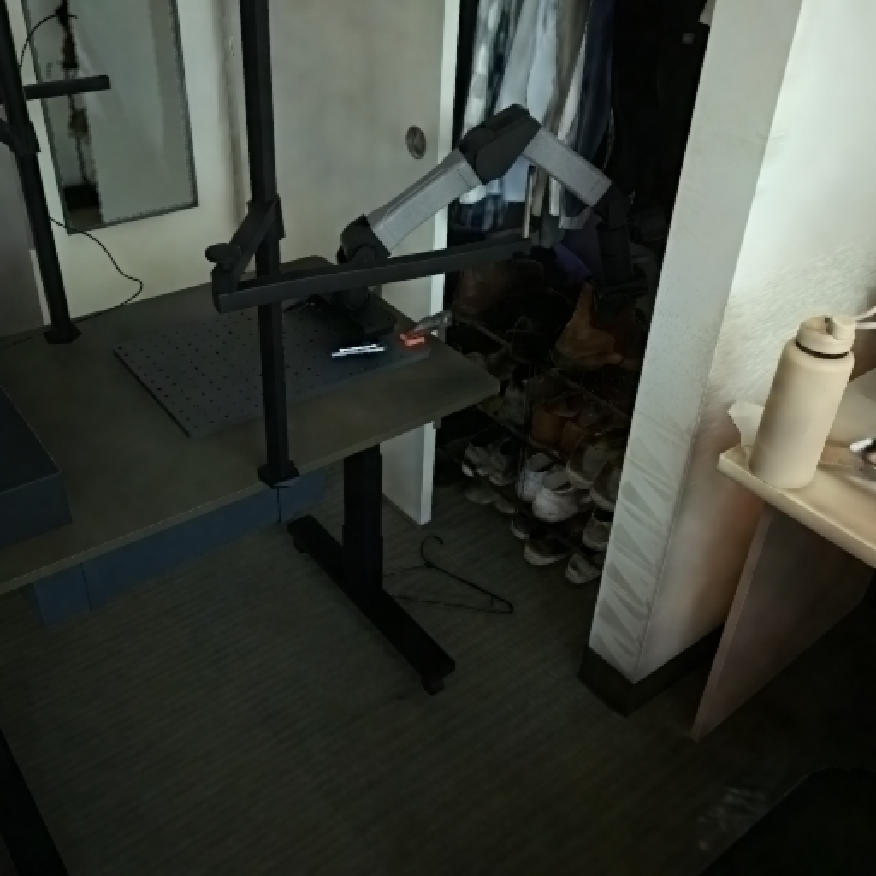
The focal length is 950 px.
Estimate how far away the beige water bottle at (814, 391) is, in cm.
125.3
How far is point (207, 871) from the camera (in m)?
1.648
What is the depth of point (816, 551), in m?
1.832
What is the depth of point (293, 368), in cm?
158.4
